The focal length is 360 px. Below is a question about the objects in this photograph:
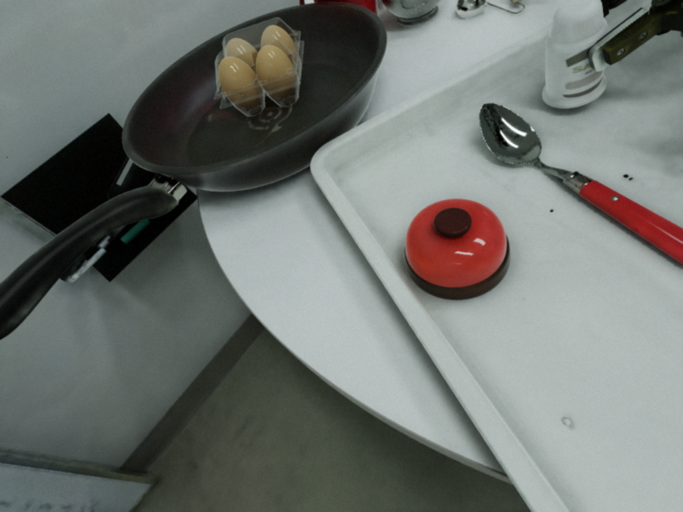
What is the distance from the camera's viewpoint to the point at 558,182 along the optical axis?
0.881 ft

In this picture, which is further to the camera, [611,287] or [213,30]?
[213,30]

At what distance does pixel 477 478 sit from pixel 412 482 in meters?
0.139

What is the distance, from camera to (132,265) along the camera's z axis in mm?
729

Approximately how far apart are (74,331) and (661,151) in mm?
888

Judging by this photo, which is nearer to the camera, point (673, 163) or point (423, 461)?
point (673, 163)

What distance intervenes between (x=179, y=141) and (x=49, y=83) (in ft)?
0.815

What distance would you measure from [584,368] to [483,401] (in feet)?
0.210

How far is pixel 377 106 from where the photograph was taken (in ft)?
1.306

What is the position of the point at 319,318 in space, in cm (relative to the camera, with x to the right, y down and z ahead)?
(-1.6, 4.6, 26.6)

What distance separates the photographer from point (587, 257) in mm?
230

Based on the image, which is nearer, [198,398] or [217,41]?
[217,41]

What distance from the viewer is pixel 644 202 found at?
9.48 inches

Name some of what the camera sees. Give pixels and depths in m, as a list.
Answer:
- small white container (571, 56): 0.266 m
- red dome (449, 248): 0.220 m
- spoon (668, 237): 0.213 m

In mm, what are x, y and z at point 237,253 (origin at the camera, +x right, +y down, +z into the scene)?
(-95, -2, 328)

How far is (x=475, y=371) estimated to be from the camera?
0.686ft

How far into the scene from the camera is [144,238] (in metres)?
0.637

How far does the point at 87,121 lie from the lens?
0.574 metres
